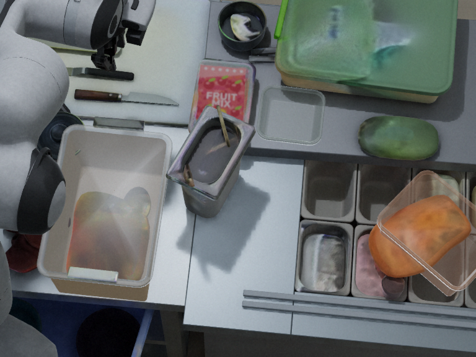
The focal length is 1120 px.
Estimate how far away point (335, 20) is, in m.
2.272
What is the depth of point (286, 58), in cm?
223.4
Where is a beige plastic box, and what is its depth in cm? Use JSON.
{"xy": [102, 287], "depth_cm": 207.6}
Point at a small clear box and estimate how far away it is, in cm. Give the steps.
Pixel: (279, 110)
Endpoints: (259, 111), (323, 119)
Size in pixels = √((323 − 259)² + (119 − 111)²) = 64 px
True size ≈ 13.0 cm
Distance from the camera = focal length × true size ÷ size in pixels = 1120 × 13.0 ÷ 64 = 227.5 cm
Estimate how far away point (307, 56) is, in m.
2.237
